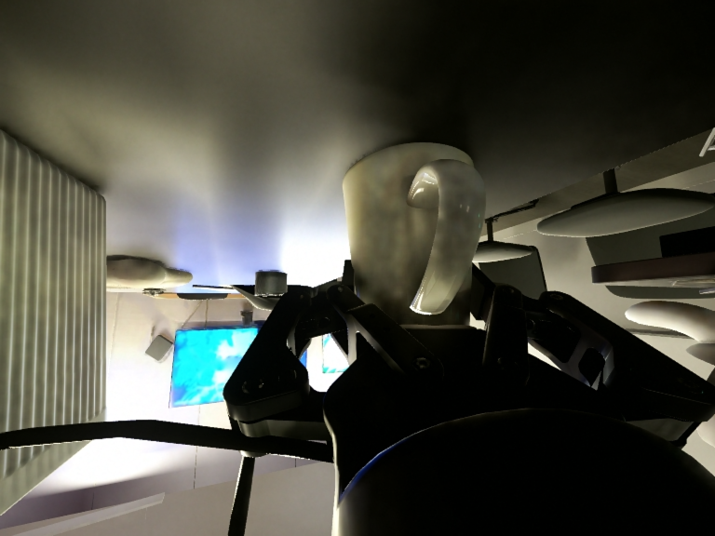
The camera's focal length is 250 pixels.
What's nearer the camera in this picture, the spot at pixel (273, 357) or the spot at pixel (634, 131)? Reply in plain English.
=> Pretty sure it's the spot at pixel (273, 357).
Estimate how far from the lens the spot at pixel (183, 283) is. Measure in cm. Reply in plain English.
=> It's roughly 59.7 centimetres from the lens.
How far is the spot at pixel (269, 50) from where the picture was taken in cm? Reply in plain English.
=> Roughly 7.8 centimetres from the viewpoint.
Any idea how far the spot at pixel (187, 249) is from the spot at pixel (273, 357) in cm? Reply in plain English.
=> 36.8 centimetres
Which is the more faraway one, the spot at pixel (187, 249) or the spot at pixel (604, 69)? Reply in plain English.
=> The spot at pixel (187, 249) is farther.
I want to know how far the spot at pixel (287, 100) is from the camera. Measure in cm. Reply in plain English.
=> Its depth is about 9.7 centimetres.
